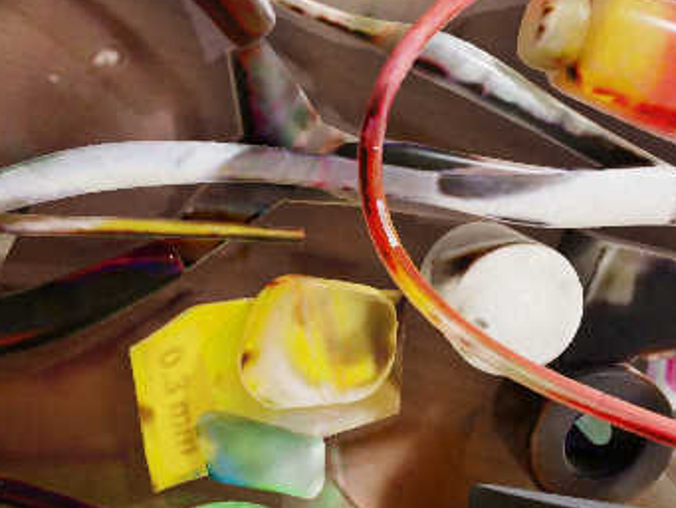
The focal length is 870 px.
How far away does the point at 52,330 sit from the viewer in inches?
6.61

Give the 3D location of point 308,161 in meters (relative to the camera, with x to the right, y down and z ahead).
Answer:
(-0.006, -0.017, 0.166)

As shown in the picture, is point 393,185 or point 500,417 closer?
point 393,185

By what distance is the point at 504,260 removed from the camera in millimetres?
176

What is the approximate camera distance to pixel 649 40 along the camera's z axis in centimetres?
17.4

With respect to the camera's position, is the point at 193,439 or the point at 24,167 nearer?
the point at 24,167

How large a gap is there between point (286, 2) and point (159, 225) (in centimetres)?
5.0

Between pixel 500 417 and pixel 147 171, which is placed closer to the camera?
pixel 147 171

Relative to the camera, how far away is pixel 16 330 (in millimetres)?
166

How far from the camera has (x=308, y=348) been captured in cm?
18.0

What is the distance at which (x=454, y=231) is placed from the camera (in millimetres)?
195

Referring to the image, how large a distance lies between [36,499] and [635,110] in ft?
0.476

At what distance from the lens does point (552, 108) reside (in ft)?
0.598

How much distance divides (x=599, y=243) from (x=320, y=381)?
6.4 centimetres

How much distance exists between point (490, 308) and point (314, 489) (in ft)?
0.193

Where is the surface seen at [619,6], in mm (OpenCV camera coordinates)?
(53, -47, 173)

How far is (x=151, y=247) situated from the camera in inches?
6.74

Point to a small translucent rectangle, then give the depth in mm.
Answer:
(294,467), 194 mm
